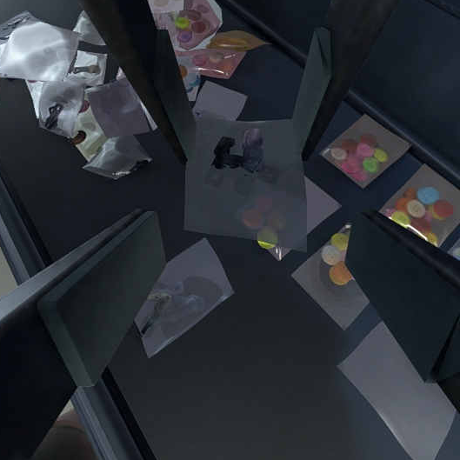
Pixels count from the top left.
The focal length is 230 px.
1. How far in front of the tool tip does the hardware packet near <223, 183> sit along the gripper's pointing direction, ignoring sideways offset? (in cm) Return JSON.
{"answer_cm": 2.4}
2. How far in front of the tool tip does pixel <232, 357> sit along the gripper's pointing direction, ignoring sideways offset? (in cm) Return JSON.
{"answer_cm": 2.8}
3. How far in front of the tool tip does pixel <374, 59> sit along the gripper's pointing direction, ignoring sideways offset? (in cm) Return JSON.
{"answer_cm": 16.8}
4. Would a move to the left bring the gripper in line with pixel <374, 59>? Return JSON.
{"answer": false}
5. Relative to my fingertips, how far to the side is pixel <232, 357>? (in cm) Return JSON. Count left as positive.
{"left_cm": 1.3}
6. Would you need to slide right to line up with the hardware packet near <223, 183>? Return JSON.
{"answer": false}
